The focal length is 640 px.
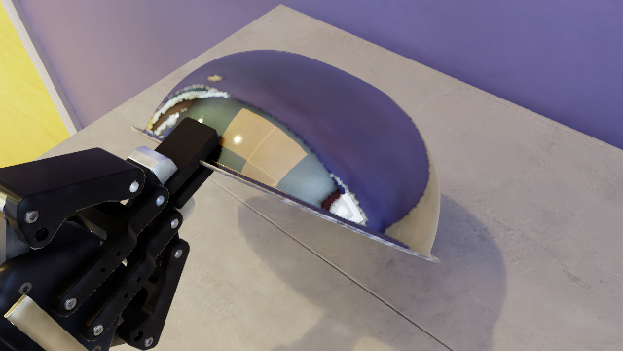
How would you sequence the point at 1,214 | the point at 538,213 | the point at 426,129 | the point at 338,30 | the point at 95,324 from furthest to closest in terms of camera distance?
the point at 338,30 > the point at 426,129 > the point at 538,213 > the point at 95,324 > the point at 1,214

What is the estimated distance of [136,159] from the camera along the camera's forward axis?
11.25 inches

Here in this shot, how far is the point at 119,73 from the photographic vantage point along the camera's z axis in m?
1.16

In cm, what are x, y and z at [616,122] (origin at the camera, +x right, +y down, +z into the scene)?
(23.7, -4.1, 49.7)

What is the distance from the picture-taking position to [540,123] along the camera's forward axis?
0.52 m

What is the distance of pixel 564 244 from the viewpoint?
17.25 inches

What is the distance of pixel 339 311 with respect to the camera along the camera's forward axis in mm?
422

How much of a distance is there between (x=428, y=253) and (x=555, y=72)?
0.23m

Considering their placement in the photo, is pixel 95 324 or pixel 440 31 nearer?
pixel 95 324

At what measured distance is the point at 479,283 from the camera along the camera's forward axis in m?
0.42

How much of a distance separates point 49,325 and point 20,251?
0.03 meters

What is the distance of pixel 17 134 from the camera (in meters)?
1.86

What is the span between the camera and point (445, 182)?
19.30 inches

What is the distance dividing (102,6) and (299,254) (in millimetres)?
741

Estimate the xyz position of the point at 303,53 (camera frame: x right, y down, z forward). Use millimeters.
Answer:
(-8, -121, 632)

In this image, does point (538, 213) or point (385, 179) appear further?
point (538, 213)

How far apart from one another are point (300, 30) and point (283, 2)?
2.21 inches
